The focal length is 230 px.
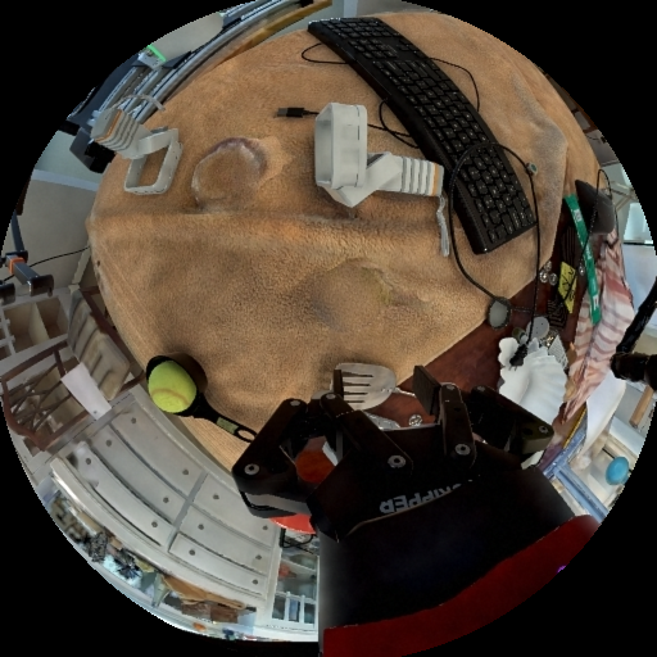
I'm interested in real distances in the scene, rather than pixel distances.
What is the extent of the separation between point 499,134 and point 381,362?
37.7 cm

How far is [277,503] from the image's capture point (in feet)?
0.21

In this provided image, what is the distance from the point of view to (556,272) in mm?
235

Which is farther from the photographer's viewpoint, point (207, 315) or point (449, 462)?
point (207, 315)

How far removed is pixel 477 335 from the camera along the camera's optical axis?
0.855 feet

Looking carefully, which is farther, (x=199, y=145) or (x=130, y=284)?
(x=130, y=284)

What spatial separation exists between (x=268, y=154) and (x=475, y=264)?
27.1 cm

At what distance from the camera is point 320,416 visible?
112 mm

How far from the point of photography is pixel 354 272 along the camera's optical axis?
0.777 feet

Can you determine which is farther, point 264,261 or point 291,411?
point 264,261

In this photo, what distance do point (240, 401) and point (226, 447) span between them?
100mm

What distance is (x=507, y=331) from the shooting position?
259 millimetres

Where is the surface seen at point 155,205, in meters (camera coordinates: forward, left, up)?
(0.204, 0.215, 0.153)

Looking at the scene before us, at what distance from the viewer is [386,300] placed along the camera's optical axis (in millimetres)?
244

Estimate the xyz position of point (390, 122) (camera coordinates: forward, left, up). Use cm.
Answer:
(19.0, -7.3, 24.3)

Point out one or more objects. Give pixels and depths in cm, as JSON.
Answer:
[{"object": "black keyboard", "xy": [427, 109], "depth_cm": 16.6}, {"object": "tennis ball", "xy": [181, 393], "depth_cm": 21.7}, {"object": "chair", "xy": [99, 345], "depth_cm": 61.2}, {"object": "power cord", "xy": [515, 363], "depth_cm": 25.1}]

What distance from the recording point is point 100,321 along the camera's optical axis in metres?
0.65

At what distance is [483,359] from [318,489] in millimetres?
300
